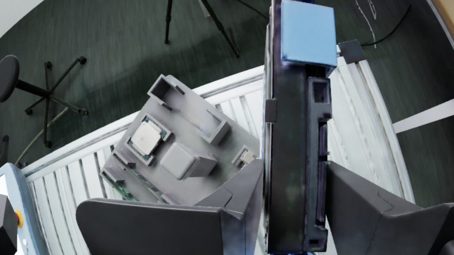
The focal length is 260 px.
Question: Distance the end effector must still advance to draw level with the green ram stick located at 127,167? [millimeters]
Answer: 219 millimeters

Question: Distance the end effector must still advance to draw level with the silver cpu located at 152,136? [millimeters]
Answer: 248 millimeters

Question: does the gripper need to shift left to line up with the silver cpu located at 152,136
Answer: yes

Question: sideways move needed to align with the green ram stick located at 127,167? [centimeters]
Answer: left 21.7 centimeters

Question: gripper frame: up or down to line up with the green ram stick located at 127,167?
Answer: down

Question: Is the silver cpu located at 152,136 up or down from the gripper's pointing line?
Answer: down

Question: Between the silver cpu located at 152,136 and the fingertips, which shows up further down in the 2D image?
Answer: the fingertips

